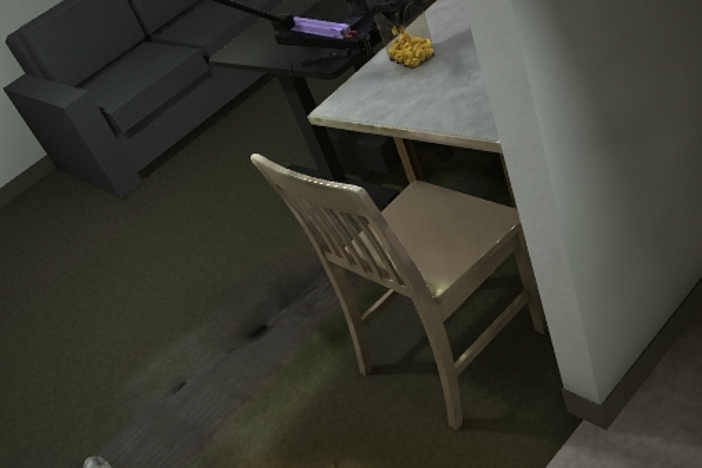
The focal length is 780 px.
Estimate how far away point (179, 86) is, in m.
4.15
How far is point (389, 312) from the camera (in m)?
2.72
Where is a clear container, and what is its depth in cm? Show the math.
Position in the image: (399, 40)
Endpoints: (383, 44), (429, 32)
Apparent size = √((429 - 383)² + (44 - 32)²) = 48 px
Actual size ≈ 15.3 cm
Distance = focal length · actual size / apparent size = 780 · 15.3 / 48 = 248.6 cm
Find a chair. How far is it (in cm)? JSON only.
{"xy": [467, 244], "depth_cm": 214.3}
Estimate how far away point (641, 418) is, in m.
2.06
